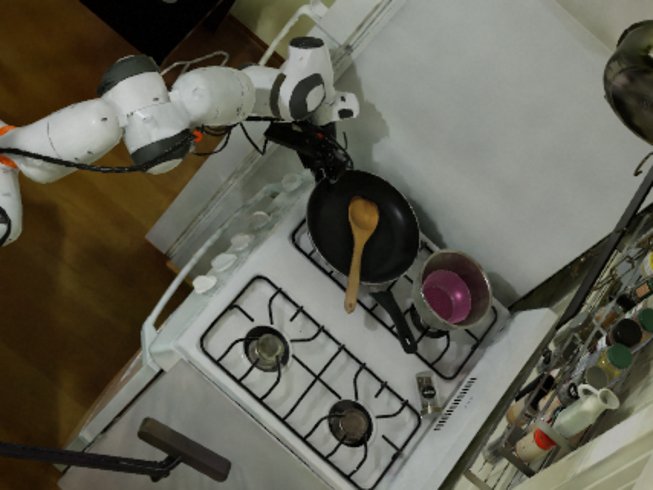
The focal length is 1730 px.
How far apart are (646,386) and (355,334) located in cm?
96.3

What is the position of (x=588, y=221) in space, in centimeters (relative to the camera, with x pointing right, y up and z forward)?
(53.8, 4.9, 356.1)

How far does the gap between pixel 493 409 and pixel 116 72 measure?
44.60 inches

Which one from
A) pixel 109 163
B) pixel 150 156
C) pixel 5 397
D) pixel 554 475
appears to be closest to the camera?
pixel 554 475

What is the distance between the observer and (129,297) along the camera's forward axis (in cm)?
448.0

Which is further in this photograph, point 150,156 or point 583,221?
point 583,221

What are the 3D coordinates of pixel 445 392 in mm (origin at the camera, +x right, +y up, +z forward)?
(251, -310, 3645)

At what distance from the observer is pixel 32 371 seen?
4.290 m

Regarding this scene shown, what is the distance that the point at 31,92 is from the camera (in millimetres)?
4622

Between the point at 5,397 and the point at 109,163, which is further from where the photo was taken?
the point at 109,163

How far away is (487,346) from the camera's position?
373.6 cm

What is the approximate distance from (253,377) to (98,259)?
1111mm

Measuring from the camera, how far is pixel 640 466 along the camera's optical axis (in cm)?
254.6

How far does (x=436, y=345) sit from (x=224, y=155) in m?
0.732

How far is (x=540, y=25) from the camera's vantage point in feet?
10.705

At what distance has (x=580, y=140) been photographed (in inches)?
134.40

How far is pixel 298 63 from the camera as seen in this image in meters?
3.421
